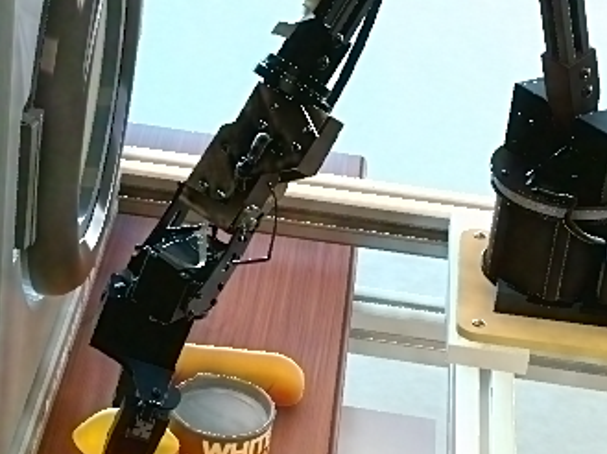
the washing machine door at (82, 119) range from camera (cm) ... 99.0
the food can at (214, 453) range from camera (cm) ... 113.7
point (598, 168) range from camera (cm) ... 119.0
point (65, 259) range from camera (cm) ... 103.8
